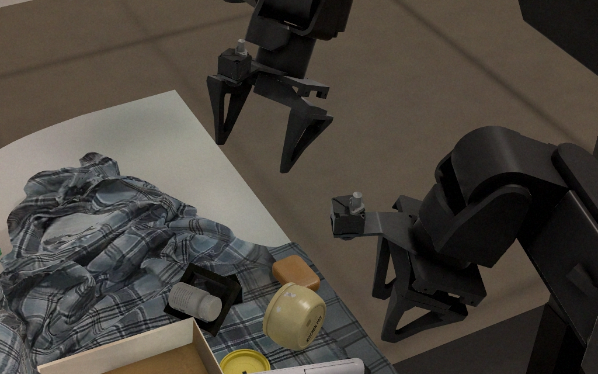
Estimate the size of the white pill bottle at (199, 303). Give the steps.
True size ≈ 6.5 cm
Edge pixels: (170, 292), (220, 312)
Size in the image = √((220 - 170)² + (312 - 292)²) = 54 px
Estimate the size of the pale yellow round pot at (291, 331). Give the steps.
True size ≈ 7.4 cm
Edge pixels: (280, 345), (308, 288)
Size in the image = √((308 - 280)² + (345 - 288)²) = 64 px
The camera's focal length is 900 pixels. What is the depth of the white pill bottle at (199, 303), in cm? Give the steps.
Distance from the camera = focal length · true size / size in the image = 900 · 6.5 / 54 = 108.3 cm
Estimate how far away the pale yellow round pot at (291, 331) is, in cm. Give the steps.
Distance from the camera = focal length · true size / size in the image = 900 · 7.4 / 64 = 104.1 cm
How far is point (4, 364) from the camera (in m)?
0.78
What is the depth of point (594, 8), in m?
0.89
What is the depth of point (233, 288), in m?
1.09
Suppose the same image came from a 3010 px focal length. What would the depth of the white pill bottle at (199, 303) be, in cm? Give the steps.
Distance from the camera = focal length · true size / size in the image = 3010 · 6.5 / 54 = 362.3 cm
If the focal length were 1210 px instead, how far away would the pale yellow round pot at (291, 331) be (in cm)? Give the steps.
Distance from the camera = focal length · true size / size in the image = 1210 · 7.4 / 64 = 139.9 cm
